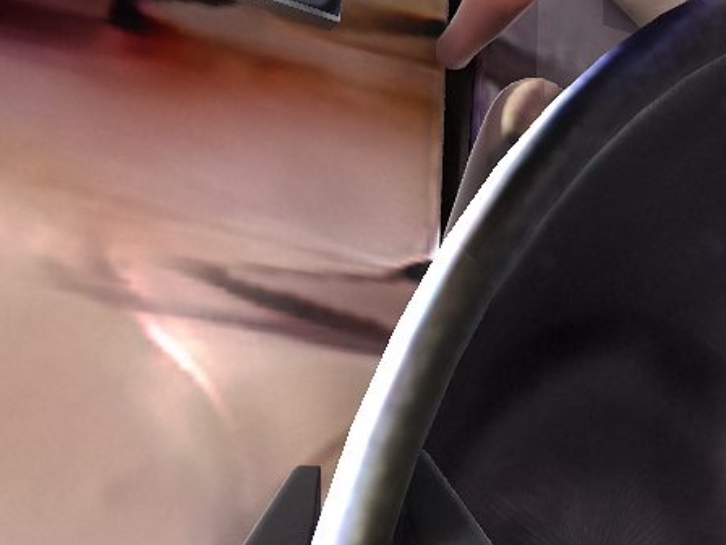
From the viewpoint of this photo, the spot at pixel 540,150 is 8.6 cm away.
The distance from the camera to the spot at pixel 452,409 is 15.5 cm.
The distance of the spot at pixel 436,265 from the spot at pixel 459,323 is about 0.5 cm.
